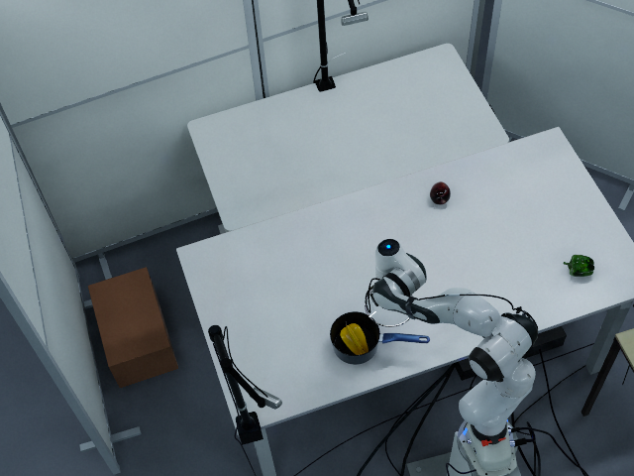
Give the depth of the green bell pepper @ [580, 270] relative to the camera.
(a) 5.51 metres
(b) 8.71 metres
(c) 3.49 metres
(d) 13.76 metres
(c)
Let me know the depth of the surface at [473, 436].
(a) 6.61 metres
(b) 1.61 metres
(c) 3.26 metres
(c)
From the camera, how far is the yellow star fruit @ [351, 333]?
(a) 3.37 metres
(b) 6.69 metres
(c) 4.75 metres
(d) 9.43 metres
(a)
Judge whether the surface at [269, 438] lies more than 9.9 metres away from the camera.
(a) No
(b) Yes
(a)
Estimate how far from the lens the surface at [298, 157] is.
(a) 3.90 metres
(b) 2.55 metres
(a)
What distance is there between the green bell pepper @ [580, 270] and the yellow star fruit @ [351, 333]?
(a) 0.86 metres
(b) 0.10 metres
(c) 0.20 metres
(d) 0.42 metres
(a)
Any idea how far the surface at [602, 284] is from the surface at [298, 157]?
(a) 1.81 metres
(b) 1.27 metres
(b)
